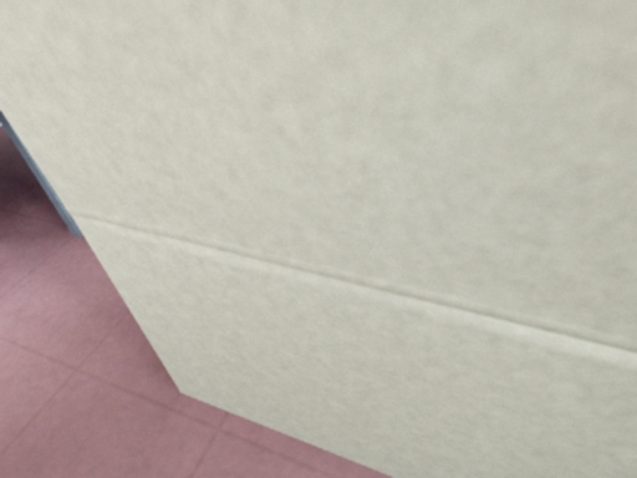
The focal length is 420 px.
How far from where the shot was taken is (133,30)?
20.07 inches

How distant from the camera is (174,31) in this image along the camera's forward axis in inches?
19.21

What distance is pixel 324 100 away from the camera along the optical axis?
1.552ft

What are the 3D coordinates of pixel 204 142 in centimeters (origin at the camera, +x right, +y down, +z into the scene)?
(-16.0, -13.5, 59.3)

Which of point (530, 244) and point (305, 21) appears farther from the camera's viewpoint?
point (530, 244)

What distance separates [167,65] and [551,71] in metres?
0.43

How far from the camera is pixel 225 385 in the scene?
1196 mm

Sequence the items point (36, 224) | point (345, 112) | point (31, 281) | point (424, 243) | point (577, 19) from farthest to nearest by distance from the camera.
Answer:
1. point (36, 224)
2. point (31, 281)
3. point (424, 243)
4. point (345, 112)
5. point (577, 19)

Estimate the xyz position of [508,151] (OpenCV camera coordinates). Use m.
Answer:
(0.194, -0.090, 0.432)

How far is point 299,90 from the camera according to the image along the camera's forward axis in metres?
0.48

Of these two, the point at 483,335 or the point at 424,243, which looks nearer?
the point at 424,243

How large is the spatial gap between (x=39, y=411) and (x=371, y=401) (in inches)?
45.86

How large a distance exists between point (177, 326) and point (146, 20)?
29.66 inches

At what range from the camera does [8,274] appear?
1909 mm

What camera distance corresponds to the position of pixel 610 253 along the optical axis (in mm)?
467

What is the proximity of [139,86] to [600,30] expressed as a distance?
52.0 cm

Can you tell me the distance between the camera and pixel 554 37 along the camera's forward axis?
1.150 feet

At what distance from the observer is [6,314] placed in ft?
5.68

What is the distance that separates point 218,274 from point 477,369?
1.618 feet

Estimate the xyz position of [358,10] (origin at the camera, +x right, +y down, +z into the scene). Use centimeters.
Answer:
(3.8, -21.3, 39.4)

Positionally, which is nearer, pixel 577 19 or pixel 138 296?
pixel 577 19

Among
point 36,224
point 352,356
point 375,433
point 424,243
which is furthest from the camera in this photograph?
point 36,224

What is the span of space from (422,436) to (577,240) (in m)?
0.64
